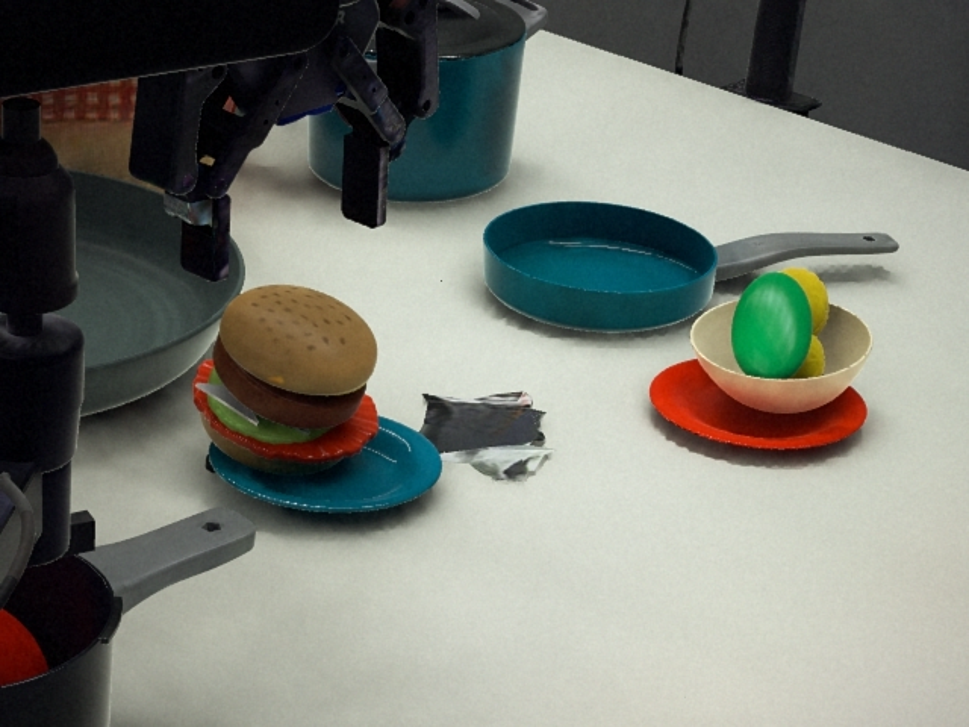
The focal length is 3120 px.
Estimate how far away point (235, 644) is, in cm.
118.5
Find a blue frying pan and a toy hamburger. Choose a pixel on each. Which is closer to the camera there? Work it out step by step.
Blue frying pan: pixel (541, 252), depth ≈ 154.9 cm
Toy hamburger: pixel (285, 385), depth ≈ 127.6 cm
Depths: 127.6 < 154.9
Closer: toy hamburger
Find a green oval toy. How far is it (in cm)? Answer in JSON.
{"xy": [797, 312], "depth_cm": 137.7}
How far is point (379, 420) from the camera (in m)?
1.34
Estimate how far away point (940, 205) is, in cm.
164.2
